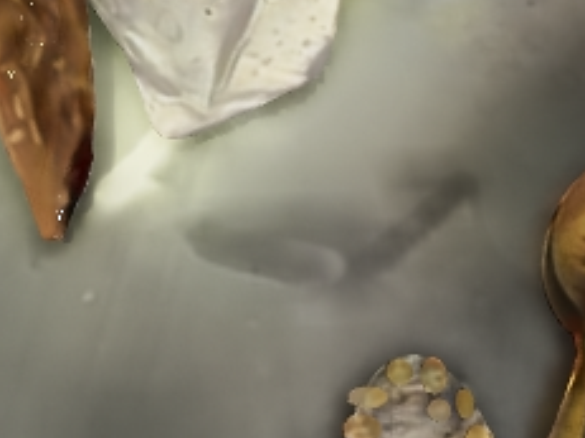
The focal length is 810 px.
[request] depth from camera for point (396, 239)
A: 26.6 centimeters
B: 53.6 centimeters
[reply] A
[request] How far are the crumpled whitish wrapper at pixel (246, 13) and point (563, 312) from each other?
A: 7.3 centimeters
B: 27.4 centimeters
C: 14.2 centimeters
D: 53.0 centimeters
[reply] C
[request] How much distance separates the camera from the crumpled whitish wrapper at pixel (246, 13)?
A: 8.6 centimeters
B: 4.9 centimeters
C: 26.6 centimeters
D: 15.1 centimeters
[reply] C
[request] Roughly how far is point (343, 231) from point (54, 375) in the actual scene?
A: 10.0 centimeters
B: 4.6 centimeters
C: 46.6 centimeters
D: 21.5 centimeters
[reply] A
